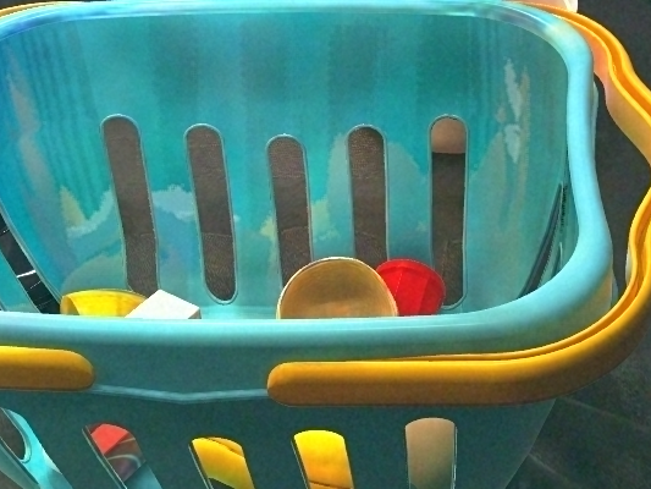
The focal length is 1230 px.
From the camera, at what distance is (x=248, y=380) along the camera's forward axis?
0.327 meters

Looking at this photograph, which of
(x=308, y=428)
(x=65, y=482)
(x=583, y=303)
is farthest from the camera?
(x=65, y=482)

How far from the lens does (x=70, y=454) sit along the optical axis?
385mm

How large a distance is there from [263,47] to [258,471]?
16.5 centimetres

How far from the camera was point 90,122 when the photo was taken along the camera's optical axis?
483 millimetres

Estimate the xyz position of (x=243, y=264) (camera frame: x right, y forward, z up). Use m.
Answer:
(-0.034, 0.505, -0.008)

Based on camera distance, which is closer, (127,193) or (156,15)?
(156,15)

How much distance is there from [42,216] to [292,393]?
0.202m

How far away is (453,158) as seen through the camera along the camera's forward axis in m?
0.590

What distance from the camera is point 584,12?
0.685 meters

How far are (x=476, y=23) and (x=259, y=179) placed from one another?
0.355 feet

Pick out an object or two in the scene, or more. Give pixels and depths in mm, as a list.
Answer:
- blue basket [385, 372]: 315 mm

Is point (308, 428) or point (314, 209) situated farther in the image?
point (314, 209)

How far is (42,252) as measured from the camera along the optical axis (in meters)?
0.490

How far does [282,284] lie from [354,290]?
0.077 m

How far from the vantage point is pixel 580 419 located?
18.07 inches

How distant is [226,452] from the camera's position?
41.8 centimetres

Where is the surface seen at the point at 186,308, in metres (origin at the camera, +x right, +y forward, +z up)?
(-0.053, 0.466, -0.024)
